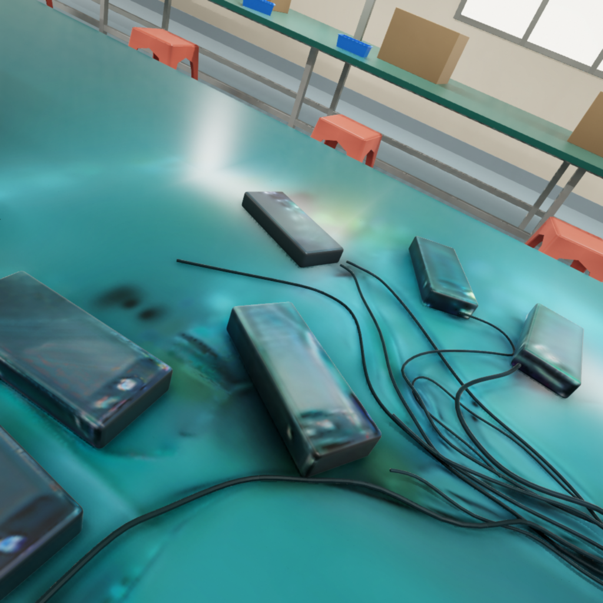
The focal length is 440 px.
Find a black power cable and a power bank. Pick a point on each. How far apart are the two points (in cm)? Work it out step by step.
Black power cable: at (309, 480), depth ≈ 31.4 cm
Power bank: at (264, 333), depth ≈ 38.0 cm
Gap in the image plane ≈ 10.7 cm
Depth gap = 38.0 - 31.4 = 6.6 cm
Total distance = √(gap in the image plane² + depth gap²) = √(10.7² + 6.6²) = 12.6 cm
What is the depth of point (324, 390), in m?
0.35
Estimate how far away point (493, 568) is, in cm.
31.1
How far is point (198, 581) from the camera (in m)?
0.25
